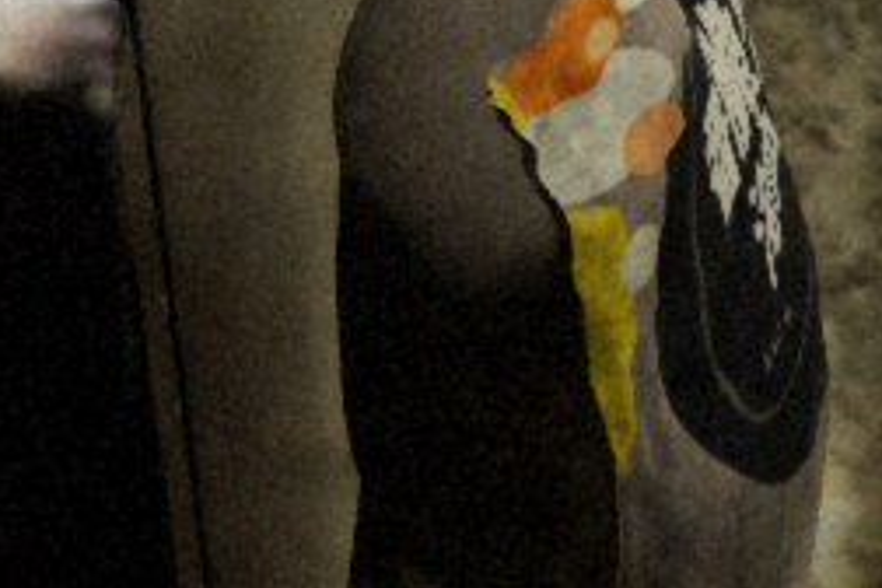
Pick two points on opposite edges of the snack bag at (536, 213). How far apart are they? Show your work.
True size ≈ 10.0 cm
Opposite edges: (336, 237), (794, 184)
Apparent size = sqrt((794 - 336)^2 + (237 - 184)^2) = 461 px
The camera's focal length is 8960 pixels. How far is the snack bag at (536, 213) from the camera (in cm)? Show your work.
Depth = focal length * true size / apparent size = 8960 * 10.0 / 461 = 194.4 cm
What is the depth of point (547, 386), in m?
1.86
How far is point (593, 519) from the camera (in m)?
1.89
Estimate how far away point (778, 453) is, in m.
1.93
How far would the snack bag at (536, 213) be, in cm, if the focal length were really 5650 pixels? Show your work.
Depth = focal length * true size / apparent size = 5650 * 10.0 / 461 = 122.6 cm
